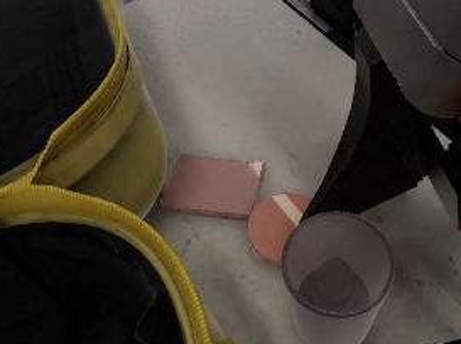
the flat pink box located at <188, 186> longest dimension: 0.076 meters
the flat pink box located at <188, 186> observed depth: 0.288 meters
